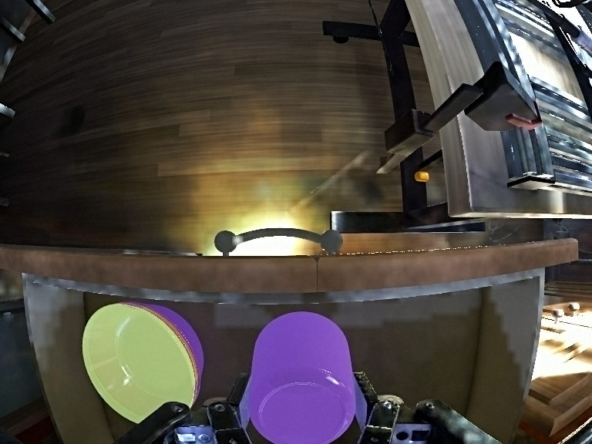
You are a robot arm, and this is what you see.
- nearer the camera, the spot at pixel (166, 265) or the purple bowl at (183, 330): the spot at pixel (166, 265)
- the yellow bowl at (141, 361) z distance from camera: 9 in
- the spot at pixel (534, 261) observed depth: 6 in
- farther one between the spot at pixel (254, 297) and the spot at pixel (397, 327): the spot at pixel (397, 327)
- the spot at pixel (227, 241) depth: 8 in
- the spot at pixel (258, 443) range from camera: 9 in
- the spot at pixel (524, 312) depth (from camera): 7 in
